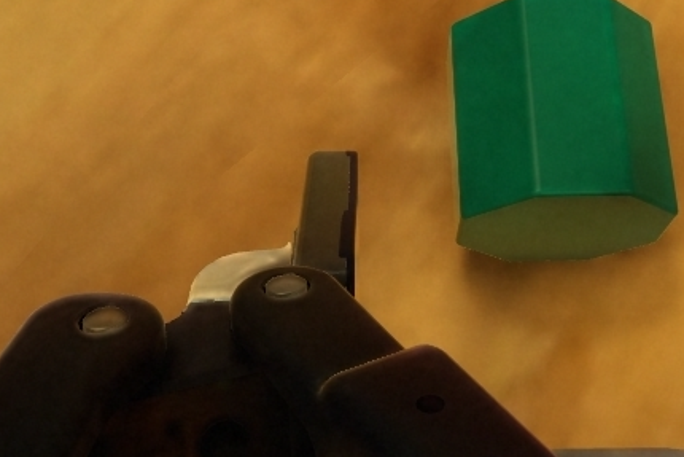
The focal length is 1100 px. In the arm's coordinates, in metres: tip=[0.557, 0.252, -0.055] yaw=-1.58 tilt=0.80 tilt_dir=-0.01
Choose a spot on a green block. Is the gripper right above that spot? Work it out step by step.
Green block: pixel (560, 97)
Spot straight below the gripper: (522, 270)
Offset right in the picture ≈ 0.003 m
Offset up in the picture ≈ 0.019 m
Picture right, in the arm's axes = (cos(yaw), sin(yaw)) = (cos(-1.58), sin(-1.58)) = (-0.009, -1.000)
Picture up, in the arm's axes = (-sin(yaw), cos(yaw)) = (1.000, -0.009)
Move = offset right × picture right + offset up × picture up = 0.003 × (-0.009, -1.000) + 0.019 × (1.000, -0.009) = (0.019, -0.003) m
Target = tip + move = (0.557, 0.252) + (0.019, -0.003) = (0.576, 0.249) m
Distance to move = √(0.019² + (-0.003)²) = 0.019 m
Lined up (within 0.02 m)? 0.019 < 0.02, so yes
